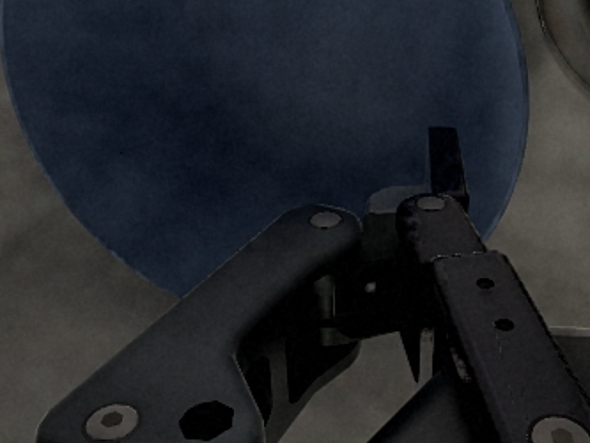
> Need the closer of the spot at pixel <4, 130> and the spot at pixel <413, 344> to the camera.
the spot at pixel <413, 344>
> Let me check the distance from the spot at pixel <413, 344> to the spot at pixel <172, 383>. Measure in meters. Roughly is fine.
0.05 meters
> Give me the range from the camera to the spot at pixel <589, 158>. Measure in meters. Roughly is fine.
0.26 meters
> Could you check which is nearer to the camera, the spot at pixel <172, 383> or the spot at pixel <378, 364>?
the spot at pixel <172, 383>
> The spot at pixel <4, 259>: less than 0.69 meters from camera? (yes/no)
yes
